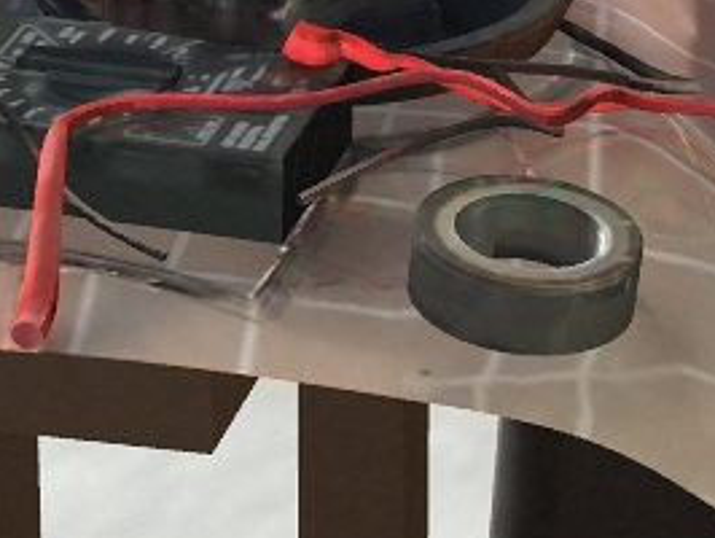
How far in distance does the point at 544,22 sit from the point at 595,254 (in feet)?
0.37

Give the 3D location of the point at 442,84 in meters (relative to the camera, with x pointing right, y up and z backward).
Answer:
(0.022, 0.048, -1.451)

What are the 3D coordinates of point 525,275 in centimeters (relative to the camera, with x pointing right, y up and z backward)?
(4.1, -0.2, -137.1)

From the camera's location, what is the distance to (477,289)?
1.37 m

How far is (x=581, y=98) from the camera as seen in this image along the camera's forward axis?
1433 mm

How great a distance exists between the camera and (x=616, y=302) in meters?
1.38

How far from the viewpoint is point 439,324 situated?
138.2cm

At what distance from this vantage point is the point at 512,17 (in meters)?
1.50

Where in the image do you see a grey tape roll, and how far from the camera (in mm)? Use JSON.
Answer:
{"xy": [525, 305], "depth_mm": 1369}

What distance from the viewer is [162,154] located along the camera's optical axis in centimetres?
140.2

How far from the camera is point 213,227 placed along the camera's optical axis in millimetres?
1407

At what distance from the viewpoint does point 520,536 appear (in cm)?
172.7
